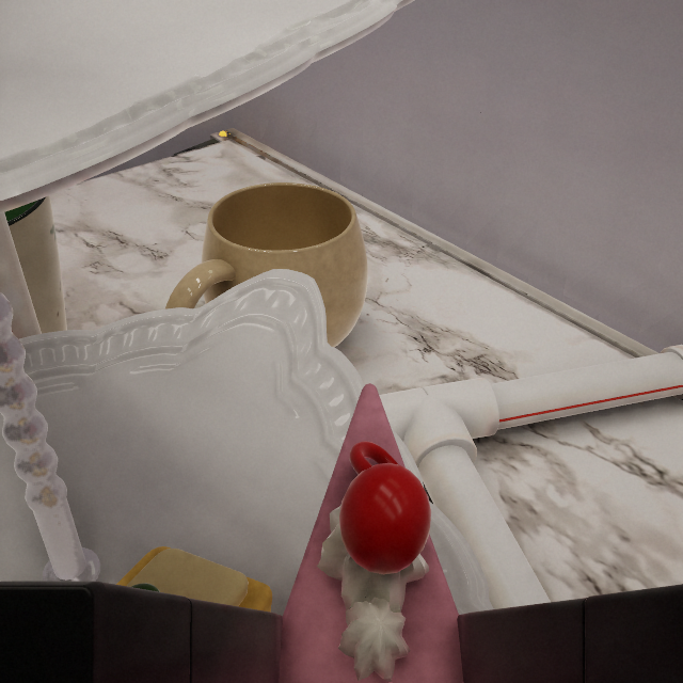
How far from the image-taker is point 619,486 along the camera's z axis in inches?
15.59

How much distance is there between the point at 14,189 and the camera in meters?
0.063

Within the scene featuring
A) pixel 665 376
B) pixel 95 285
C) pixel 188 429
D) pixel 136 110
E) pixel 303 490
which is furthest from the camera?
pixel 95 285

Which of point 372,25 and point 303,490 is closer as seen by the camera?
point 372,25

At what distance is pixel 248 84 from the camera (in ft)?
0.278

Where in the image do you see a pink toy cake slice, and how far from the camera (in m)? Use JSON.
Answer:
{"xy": [376, 580], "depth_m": 0.107}

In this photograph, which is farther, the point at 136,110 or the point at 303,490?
the point at 303,490

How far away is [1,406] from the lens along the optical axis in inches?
6.09

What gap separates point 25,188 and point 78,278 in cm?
52.2

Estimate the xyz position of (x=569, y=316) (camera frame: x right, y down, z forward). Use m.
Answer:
(0.160, -0.018, 0.537)

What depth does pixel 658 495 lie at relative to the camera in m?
0.391

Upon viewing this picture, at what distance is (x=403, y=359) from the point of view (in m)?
0.481

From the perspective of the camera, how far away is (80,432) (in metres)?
0.232

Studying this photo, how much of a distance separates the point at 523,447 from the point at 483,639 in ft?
1.096

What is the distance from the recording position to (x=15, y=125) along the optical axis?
0.095 meters

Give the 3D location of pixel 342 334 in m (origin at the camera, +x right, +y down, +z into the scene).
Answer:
(0.000, -0.004, 0.458)

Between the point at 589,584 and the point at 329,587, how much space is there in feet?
0.892

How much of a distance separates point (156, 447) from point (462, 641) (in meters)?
0.143
